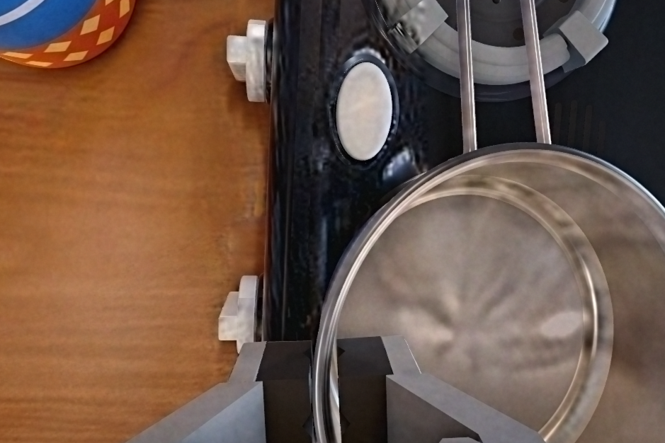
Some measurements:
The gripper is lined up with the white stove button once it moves 1.0cm to the right and 5.5cm up.
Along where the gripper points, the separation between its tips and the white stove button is 3.5cm.
